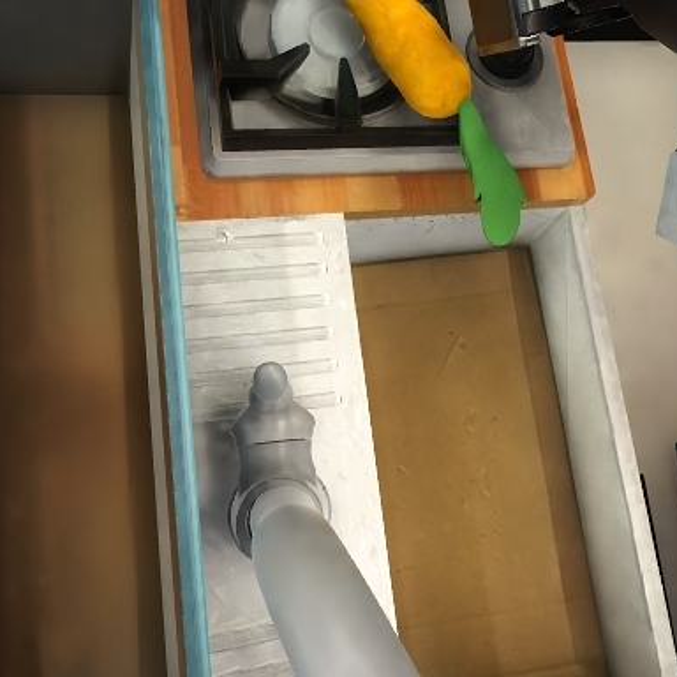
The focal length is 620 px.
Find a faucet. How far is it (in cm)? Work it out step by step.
Location: (341, 626)
Opposite edges: (273, 622), (361, 573)
Span in pixels = √((361 - 273)² + (622 - 573)²) = 101 px
Real span ≈ 1.9 cm
Distance = focal length · real span / span in pixels = 620 · 1.9 / 101 = 11.7 cm
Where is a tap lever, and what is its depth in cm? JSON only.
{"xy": [295, 422], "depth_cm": 26.8}
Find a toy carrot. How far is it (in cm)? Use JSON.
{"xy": [415, 71], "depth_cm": 31.4}
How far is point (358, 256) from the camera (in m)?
0.43
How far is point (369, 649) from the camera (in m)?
0.11
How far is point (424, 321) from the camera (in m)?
0.45
